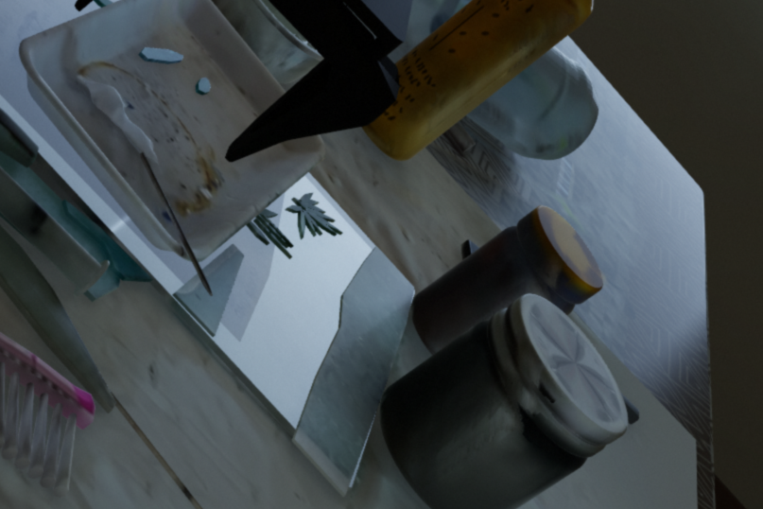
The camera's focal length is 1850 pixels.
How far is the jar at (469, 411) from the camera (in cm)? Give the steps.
Actual size ~ 10.0 cm
Endpoints: (430, 356), (532, 499)
Size in the image = sqrt((532 - 430)**2 + (499 - 356)**2) = 176 px
Depth = focal length * actual size / size in the image = 1850 * 10.0 / 176 = 105.1 cm
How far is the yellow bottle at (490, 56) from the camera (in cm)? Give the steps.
Actual size ~ 6.1 cm
Endpoints: (456, 13), (510, 80)
Size in the image = sqrt((510 - 456)**2 + (80 - 13)**2) = 86 px
Depth = focal length * actual size / size in the image = 1850 * 6.1 / 86 = 131.2 cm
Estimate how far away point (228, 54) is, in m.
1.209
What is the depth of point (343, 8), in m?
0.738
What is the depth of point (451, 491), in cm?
105.3
